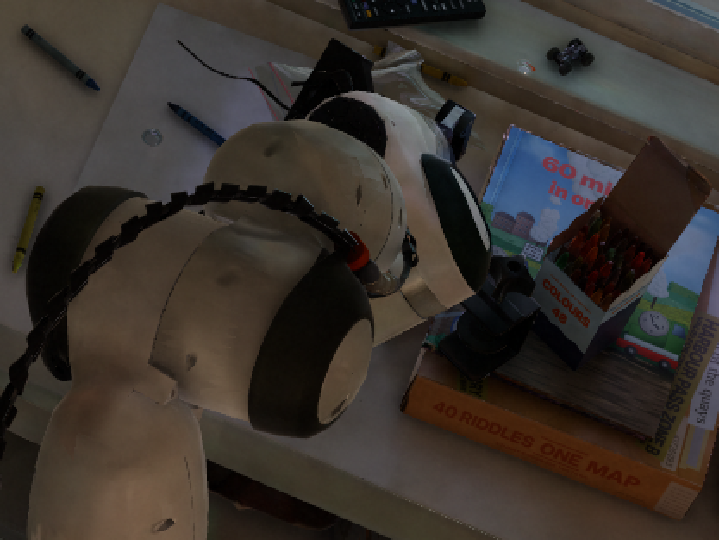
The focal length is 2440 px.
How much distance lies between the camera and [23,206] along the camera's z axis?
2.038 metres

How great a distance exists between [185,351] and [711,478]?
730 mm

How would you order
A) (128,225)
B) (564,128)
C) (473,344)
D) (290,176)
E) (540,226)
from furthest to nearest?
(564,128) → (540,226) → (473,344) → (290,176) → (128,225)

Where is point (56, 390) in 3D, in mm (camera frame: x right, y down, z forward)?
(-249, 99, 2006)

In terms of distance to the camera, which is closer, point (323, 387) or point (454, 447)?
point (323, 387)

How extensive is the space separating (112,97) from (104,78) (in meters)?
0.022

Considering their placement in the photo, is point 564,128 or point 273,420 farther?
point 564,128

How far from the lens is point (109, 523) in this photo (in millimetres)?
1424

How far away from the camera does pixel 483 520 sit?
1.957 m

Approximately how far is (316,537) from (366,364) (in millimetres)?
937

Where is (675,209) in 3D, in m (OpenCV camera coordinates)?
(0.247, -0.047, 1.907)

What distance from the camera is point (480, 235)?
5.964 feet

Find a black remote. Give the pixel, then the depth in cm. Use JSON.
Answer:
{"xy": [404, 4], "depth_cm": 214.1}

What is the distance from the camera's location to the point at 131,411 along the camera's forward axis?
1.425 meters

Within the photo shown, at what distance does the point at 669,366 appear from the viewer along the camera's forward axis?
2013 millimetres

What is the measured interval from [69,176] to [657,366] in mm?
519

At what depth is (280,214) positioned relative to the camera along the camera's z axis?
1.493 meters

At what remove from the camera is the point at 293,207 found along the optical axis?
1.431 meters
